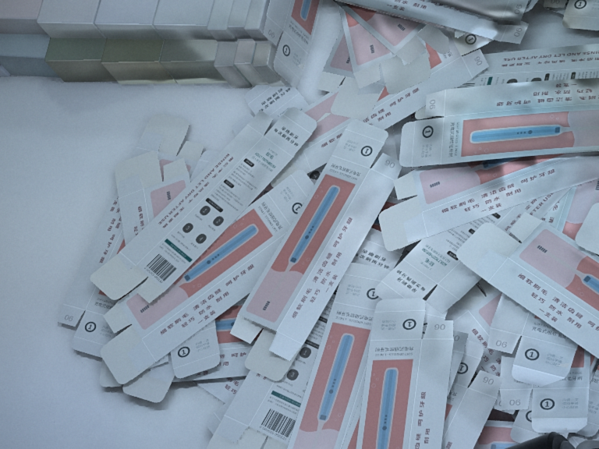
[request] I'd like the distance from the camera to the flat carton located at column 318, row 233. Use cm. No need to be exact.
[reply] 190 cm
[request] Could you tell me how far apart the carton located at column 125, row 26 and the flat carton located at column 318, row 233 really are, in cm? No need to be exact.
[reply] 30 cm
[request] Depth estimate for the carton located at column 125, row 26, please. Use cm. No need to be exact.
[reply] 204 cm
